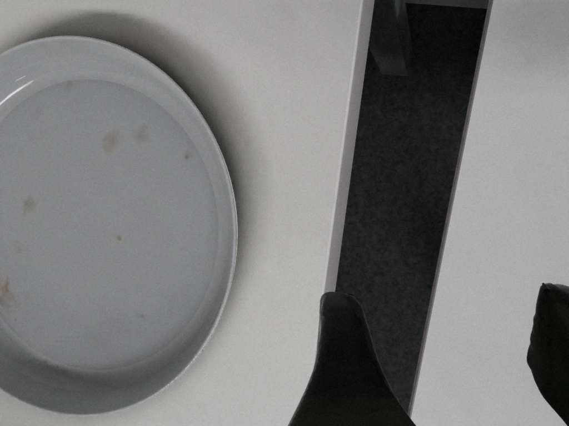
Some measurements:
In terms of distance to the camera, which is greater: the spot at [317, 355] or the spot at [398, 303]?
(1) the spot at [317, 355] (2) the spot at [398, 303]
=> 2
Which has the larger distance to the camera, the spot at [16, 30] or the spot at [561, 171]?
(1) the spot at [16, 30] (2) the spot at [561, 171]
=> 1
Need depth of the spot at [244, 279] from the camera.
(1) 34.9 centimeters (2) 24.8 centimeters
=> 2
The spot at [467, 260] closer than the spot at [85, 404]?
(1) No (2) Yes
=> 2
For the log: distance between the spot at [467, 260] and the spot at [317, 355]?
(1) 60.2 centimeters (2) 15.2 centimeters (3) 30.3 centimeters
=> 2
